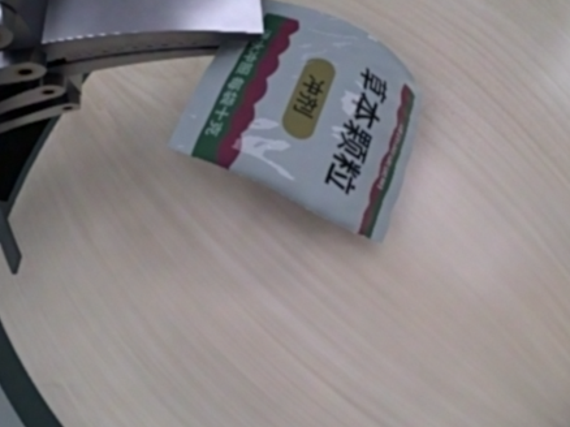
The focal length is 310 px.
- Estimate depth: point (234,85). Reply in plain English.
- In camera coordinates, point (234,85) has a depth of 72 millimeters.
- Compute the norm of the vector from point (322,112) to point (374,78). Reply in plain English.
- Between point (322,112) and point (374,78), the distance is 20 millimeters.
- Checking: how far is point (241,38) from my camera right now? Reply in plain English.
- Looking through the camera, point (241,38) is about 72 millimeters away.
- distance camera point (322,112)
Reply in plain English.
- Looking through the camera, point (322,112) is about 71 millimeters away.
- the depth at point (305,137)? Reply in plain English.
- Looking through the camera, point (305,137) is about 70 millimeters away.
- what depth is point (132,56) at
Reply in plain English.
- In camera coordinates, point (132,56) has a depth of 69 millimeters.
- Please determine how far apart point (132,56) and point (227,155) are. Reply in plain English.
- As the crow flies, point (132,56) to point (227,155) is 41 millimeters.
